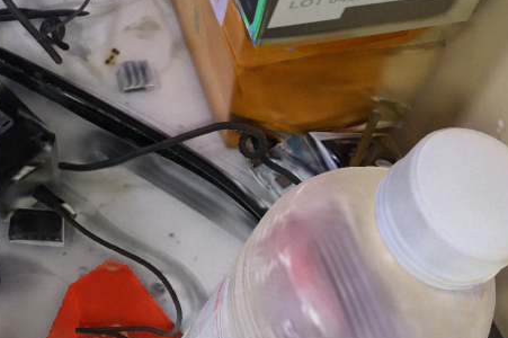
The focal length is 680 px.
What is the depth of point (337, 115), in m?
0.35
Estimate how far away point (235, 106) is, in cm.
32.3
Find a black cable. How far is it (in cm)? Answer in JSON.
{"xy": [259, 149], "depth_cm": 32.8}
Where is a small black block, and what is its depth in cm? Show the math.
Pixel: (23, 221)
Endpoints: (9, 225), (64, 228)
Apparent size = sqrt((64 - 9)**2 + (228 - 225)**2) = 55 px
Real size ~ 2.5 cm
Depth = focal length * real size / apparent size = 680 * 2.5 / 55 = 30.9 cm
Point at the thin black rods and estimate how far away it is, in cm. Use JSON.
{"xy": [42, 74], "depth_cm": 35.8}
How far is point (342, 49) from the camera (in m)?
0.31
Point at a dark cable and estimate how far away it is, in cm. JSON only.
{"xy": [58, 12], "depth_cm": 38.5}
